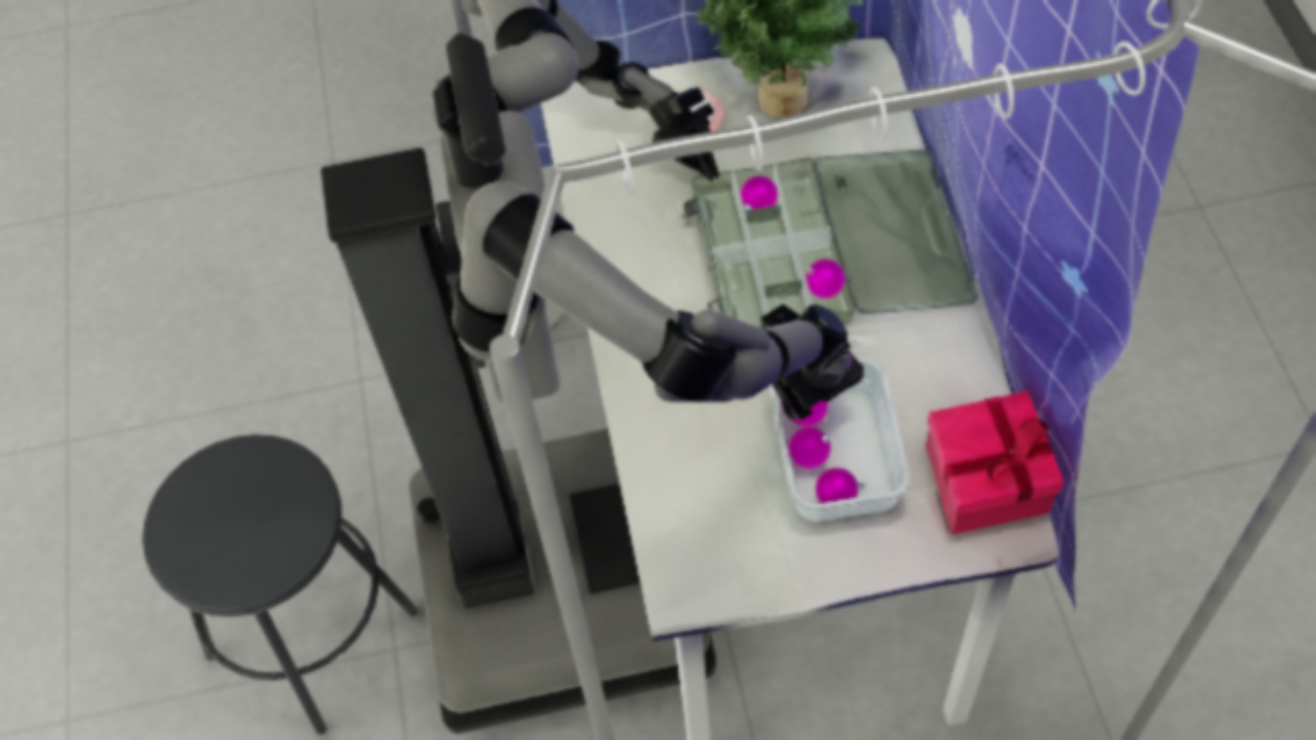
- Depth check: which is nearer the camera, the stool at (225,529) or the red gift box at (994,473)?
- The red gift box.
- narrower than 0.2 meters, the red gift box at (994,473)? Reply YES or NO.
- YES.
